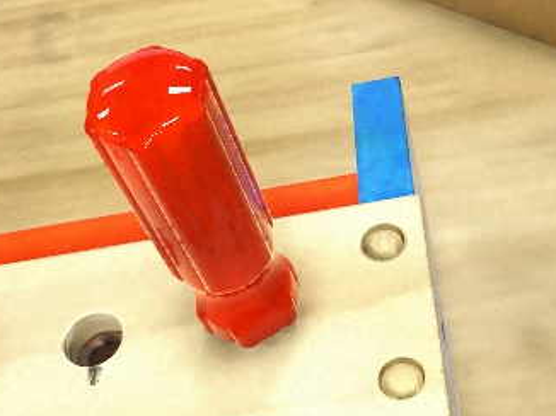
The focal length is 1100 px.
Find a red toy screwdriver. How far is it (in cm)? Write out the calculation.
Pixel: (173, 183)
Edges: (141, 225), (252, 170)
Apparent size = √((252 − 141)² + (225 − 170)²) = 124 px
True size ≈ 2.5 cm
Distance from the camera = focal length × true size / apparent size = 1100 × 2.5 / 124 = 22.2 cm
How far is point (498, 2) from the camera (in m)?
0.442
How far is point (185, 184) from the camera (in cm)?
20.5
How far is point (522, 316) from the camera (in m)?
0.385
